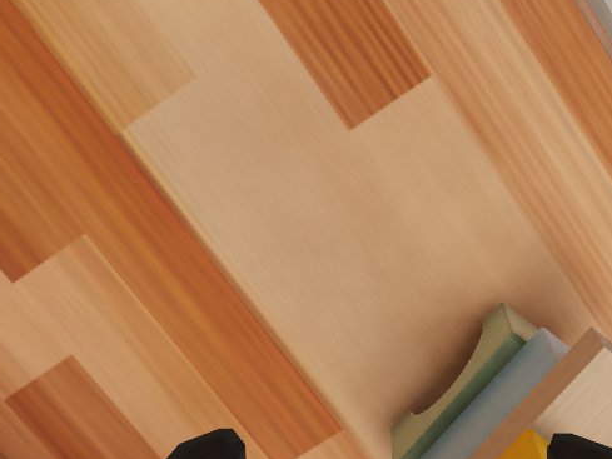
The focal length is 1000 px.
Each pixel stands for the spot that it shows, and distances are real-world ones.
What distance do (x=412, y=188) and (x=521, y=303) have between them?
5.4cm

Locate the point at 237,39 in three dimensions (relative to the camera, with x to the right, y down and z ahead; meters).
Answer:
(-0.021, -0.058, 0.310)

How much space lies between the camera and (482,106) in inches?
12.24

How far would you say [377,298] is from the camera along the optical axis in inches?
13.02

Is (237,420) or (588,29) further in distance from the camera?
(237,420)

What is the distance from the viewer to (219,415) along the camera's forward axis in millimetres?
346

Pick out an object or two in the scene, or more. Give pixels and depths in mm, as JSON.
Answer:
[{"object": "blue rectangular block", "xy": [525, 378], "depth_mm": 283}, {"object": "green block", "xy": [506, 324], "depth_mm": 309}]

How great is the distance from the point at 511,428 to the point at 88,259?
0.149 m

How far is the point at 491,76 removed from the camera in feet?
1.011

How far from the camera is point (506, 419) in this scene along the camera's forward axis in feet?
0.902

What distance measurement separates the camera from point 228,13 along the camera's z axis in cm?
30.8

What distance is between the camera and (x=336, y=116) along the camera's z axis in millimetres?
315

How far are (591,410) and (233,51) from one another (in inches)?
5.96

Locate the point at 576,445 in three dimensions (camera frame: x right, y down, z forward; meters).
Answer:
(0.046, 0.037, 0.165)

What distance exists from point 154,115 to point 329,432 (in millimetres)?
122

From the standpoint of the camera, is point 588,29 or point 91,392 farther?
point 91,392

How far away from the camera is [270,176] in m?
0.322

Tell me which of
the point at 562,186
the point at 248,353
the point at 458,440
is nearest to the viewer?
the point at 458,440
